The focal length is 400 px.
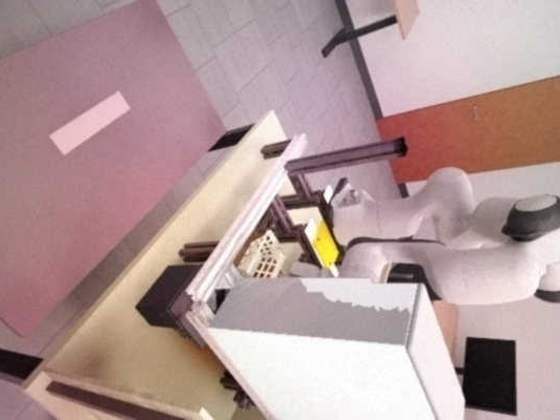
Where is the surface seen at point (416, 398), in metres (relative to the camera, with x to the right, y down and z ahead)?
(0.240, 0.332, 0.715)

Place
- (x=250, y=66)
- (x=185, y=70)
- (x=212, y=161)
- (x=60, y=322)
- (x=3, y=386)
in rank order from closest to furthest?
1. (x=185, y=70)
2. (x=3, y=386)
3. (x=60, y=322)
4. (x=212, y=161)
5. (x=250, y=66)

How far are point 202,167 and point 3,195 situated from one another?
1505 millimetres

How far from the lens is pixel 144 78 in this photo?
3.312 ft

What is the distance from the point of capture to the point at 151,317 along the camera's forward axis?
2.993 ft

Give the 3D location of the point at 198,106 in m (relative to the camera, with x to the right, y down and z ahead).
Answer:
(-0.240, -0.302, 1.163)

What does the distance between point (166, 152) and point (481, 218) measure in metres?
0.80

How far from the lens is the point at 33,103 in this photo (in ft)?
2.54

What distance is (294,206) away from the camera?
4.481 feet

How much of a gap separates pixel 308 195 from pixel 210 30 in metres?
1.56

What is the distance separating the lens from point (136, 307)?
3.002ft

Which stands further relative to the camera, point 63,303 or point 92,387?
point 63,303

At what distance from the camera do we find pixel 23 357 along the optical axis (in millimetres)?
858

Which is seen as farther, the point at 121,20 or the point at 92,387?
the point at 121,20

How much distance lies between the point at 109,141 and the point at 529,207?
88.0 centimetres

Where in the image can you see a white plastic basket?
[243, 267]

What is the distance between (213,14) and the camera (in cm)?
241.9

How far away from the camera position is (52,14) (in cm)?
157.5
